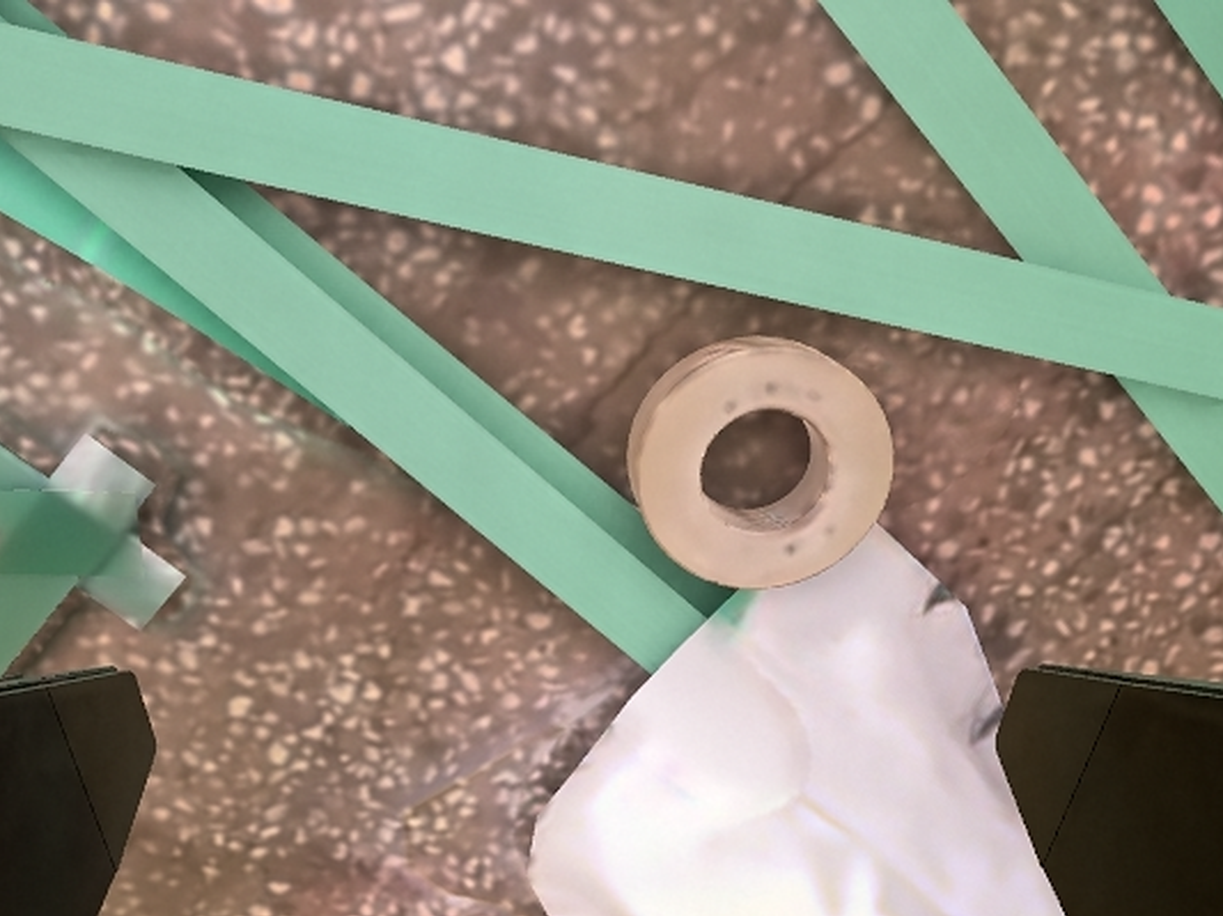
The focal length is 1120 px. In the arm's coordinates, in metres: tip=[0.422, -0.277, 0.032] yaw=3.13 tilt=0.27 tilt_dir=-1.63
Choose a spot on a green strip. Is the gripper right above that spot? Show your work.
Green strip: pixel (384, 418)
Spot straight below the gripper: (556, 383)
Error right in the image ≈ -0.030 m
Error up in the image ≈ -0.004 m
Image right, in the arm's axes = (cos(yaw), sin(yaw)) = (cos(3.13), sin(3.13)) = (-1.000, 0.012)
Image up, in the arm's axes = (-sin(yaw), cos(yaw)) = (-0.012, -1.000)
Move = error right * image right + error up * image up = -0.030 * (-1.000, 0.012) + (-0.004) * (-0.012, -1.000) = (0.030, 0.004) m
Target = tip + move = (0.422, -0.277) + (0.030, 0.004) = (0.452, -0.273) m
Distance to move = sqrt(0.030^2 + 0.004^2) = 0.030 m
Lined up (within 0.02 m)? 0.030 >= 0.02, so no
